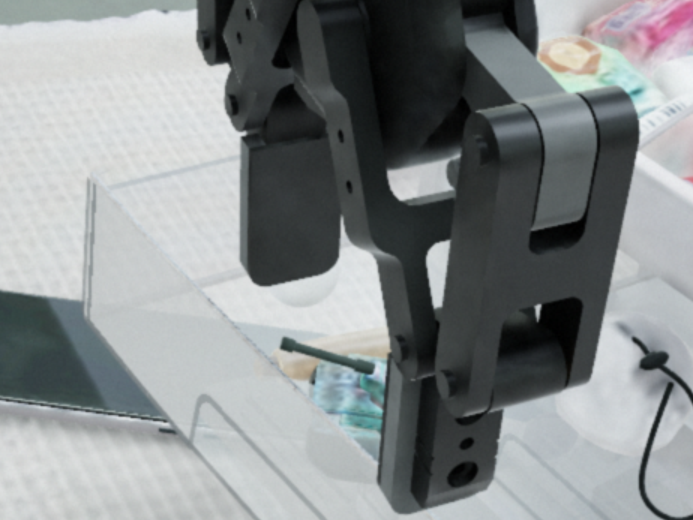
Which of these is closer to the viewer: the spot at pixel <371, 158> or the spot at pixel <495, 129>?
The spot at pixel <495, 129>.

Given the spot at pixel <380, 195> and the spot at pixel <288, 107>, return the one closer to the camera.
The spot at pixel <380, 195>.

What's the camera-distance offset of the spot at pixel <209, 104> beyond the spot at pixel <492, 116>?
66.5 centimeters.

